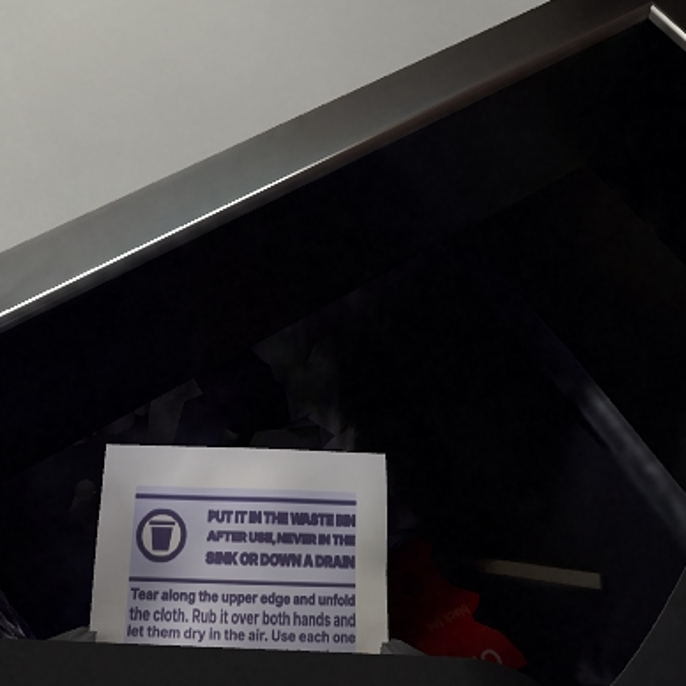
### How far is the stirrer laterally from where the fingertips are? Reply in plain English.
117 mm to the right or so.

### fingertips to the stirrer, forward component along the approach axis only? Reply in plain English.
239 mm or so.

